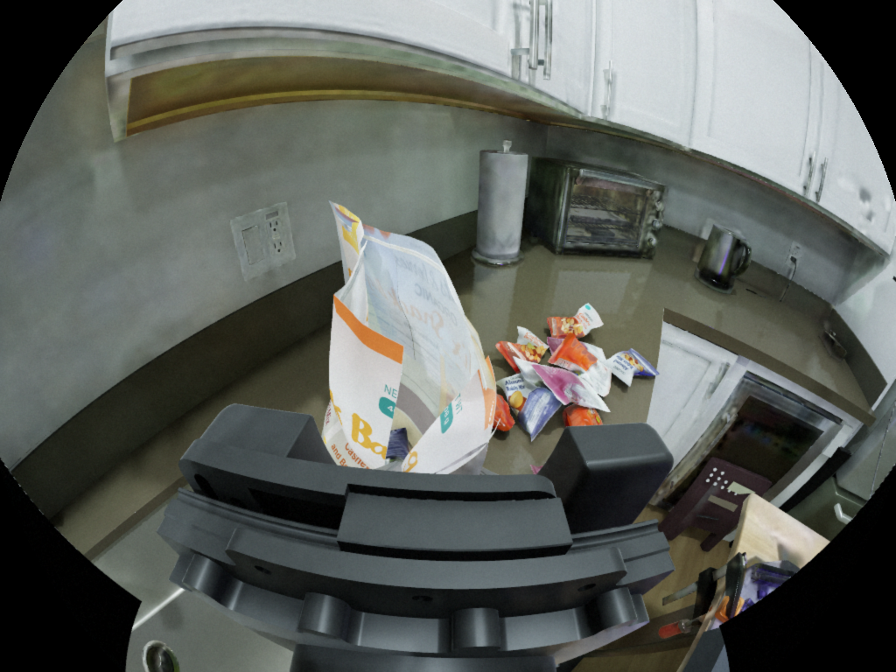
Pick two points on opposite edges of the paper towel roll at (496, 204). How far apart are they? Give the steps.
Real span ≈ 12.4 cm
Opposite edges: (477, 204), (524, 205)
Apparent span = √((524 - 477)² + (205 - 204)²) = 47 px
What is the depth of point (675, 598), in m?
0.339
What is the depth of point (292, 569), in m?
0.026
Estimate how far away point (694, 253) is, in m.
1.065
